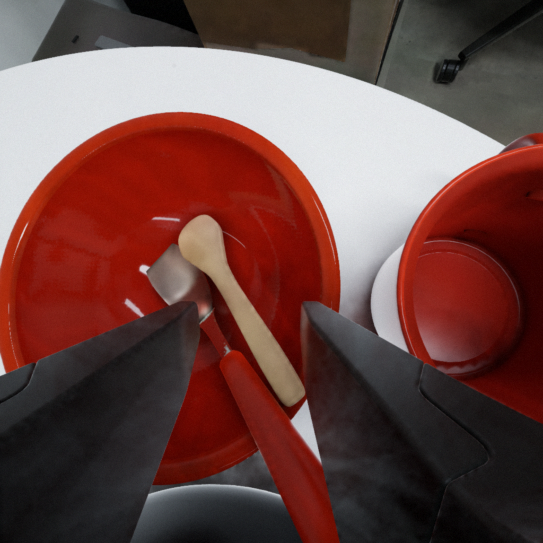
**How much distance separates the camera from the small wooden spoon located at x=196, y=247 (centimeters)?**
~16.0 cm

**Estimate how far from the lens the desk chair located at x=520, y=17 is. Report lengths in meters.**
~0.755 m

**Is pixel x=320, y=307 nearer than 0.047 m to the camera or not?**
No

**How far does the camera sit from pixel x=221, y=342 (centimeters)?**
~13.2 cm

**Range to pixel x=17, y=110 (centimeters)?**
~22.4 cm

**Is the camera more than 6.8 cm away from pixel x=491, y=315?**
Yes

